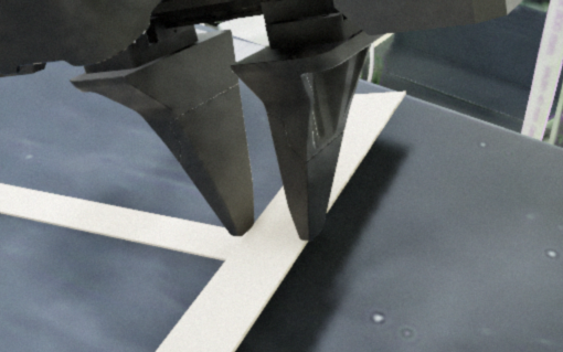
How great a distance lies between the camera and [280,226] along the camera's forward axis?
0.252 meters

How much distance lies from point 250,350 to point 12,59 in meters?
0.127

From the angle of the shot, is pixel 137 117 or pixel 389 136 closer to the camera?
pixel 389 136

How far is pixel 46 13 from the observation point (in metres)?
0.147

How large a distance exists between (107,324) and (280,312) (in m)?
0.063

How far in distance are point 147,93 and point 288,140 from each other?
0.048m

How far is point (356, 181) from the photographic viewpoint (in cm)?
30.5

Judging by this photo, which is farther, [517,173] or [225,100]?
[517,173]

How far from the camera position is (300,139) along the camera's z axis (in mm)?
210

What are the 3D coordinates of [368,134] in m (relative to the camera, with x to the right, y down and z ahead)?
(0.036, -0.018, 0.290)

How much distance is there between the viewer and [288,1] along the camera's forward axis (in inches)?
7.71

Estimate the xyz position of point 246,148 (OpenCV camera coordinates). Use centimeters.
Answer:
(-1.3, -1.0, 25.7)

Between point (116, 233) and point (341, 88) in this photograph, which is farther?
point (116, 233)

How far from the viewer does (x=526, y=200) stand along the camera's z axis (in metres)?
0.291

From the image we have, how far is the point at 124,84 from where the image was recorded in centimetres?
21.6

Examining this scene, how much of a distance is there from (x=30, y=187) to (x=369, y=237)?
0.155 metres

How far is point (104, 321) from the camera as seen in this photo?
252mm
